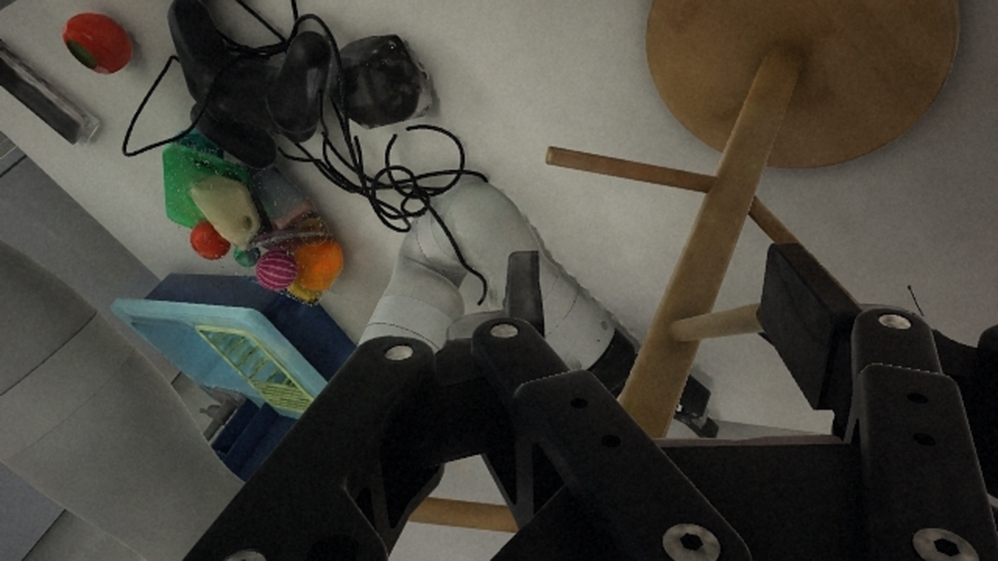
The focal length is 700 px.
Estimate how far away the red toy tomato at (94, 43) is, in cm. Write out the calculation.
True span: about 5.3 cm
Opposite edges: (78, 60), (116, 22)
Span in the image = sqrt((116 - 78)^2 + (60 - 22)^2) = 54 px
Depth = focal length * true span / span in the image = 700 * 5.3 / 54 = 68.7 cm
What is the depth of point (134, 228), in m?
1.082
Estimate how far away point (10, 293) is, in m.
0.371
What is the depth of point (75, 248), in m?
1.187
